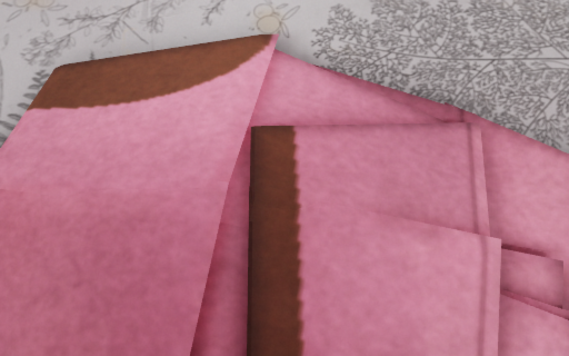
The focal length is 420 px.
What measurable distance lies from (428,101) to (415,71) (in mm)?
18

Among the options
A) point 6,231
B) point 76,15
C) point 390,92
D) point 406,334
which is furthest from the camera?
point 76,15

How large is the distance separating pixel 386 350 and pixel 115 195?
0.093 meters

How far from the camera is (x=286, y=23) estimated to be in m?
0.183

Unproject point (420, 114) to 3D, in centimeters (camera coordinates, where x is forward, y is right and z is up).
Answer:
(15.6, 5.1, 2.4)

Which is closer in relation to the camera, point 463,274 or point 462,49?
point 463,274

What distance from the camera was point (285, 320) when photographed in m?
0.112

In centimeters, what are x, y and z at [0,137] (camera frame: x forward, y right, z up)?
(17.2, -11.8, 1.7)

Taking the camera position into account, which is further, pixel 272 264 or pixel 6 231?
pixel 6 231

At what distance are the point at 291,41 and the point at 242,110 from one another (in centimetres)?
5.8

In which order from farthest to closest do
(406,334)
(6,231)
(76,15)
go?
(76,15) → (6,231) → (406,334)

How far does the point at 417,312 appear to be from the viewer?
11.5cm

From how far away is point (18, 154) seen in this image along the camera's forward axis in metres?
0.148

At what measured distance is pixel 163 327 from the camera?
0.111 m

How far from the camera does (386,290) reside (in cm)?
11.6

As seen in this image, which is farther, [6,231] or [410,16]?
[410,16]

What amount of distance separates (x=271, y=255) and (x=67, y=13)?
154 mm

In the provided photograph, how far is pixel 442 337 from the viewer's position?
11.3 centimetres

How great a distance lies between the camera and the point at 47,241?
0.431 ft

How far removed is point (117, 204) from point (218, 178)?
0.109 ft

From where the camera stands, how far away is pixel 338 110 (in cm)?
15.0

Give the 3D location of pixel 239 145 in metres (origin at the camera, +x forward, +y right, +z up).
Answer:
(0.133, -0.014, 0.010)
